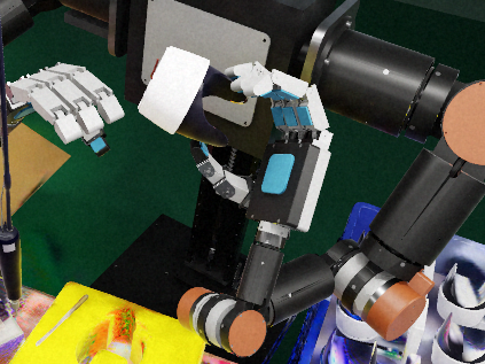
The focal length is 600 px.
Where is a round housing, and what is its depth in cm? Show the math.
Location: (192, 72)
Opposite edges: (178, 134), (208, 60)
Size in pixels = √((208 - 178)² + (134 - 60)²) = 80 px
Physical size ≈ 10.6 cm
Distance = focal length × physical size / size in pixels = 600 × 10.6 / 80 = 79.5 cm
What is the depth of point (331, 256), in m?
0.949
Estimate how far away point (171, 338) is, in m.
1.039
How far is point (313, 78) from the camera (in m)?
0.939
